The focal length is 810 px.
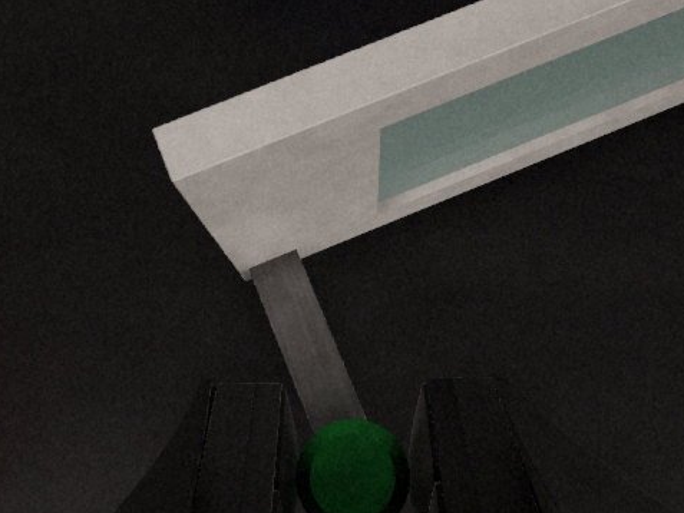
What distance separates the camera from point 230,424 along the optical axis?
0.360 feet

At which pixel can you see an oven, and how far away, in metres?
[261,152], 0.106 metres

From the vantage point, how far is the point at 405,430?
187 millimetres

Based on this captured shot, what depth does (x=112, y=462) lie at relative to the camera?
0.19 meters

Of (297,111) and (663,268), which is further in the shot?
(663,268)

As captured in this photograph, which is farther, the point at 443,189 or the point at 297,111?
the point at 443,189

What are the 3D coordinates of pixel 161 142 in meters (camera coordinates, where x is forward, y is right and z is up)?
(0.105, -0.023, 0.015)

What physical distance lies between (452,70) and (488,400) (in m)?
0.04

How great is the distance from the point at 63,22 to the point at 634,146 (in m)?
0.15

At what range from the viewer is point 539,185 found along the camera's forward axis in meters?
0.20

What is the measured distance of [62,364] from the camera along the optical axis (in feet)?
0.63

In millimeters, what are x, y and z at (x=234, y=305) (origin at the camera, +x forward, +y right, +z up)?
(195, -26, -12)

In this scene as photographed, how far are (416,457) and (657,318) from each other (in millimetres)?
108

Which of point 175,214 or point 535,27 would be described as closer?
point 535,27

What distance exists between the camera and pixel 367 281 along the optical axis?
19.5cm

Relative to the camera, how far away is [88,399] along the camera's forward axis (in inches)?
7.50

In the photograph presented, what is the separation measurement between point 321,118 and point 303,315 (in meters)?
0.06

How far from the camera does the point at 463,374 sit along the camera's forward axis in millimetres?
189
